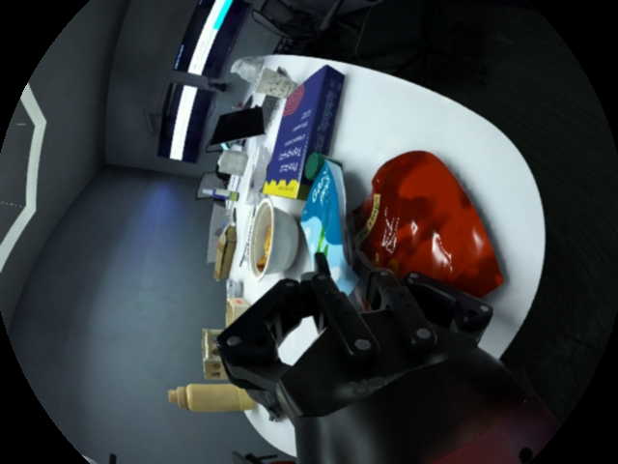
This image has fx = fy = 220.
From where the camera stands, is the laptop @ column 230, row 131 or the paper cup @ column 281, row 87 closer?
The paper cup.
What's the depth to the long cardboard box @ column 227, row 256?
Roughly 99.0 cm.
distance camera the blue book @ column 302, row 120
Roughly 34.2 cm.
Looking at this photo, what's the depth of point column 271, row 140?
Roughly 68.5 cm.
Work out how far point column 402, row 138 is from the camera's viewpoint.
Roughly 20.4 cm.
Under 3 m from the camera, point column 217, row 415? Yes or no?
Yes.
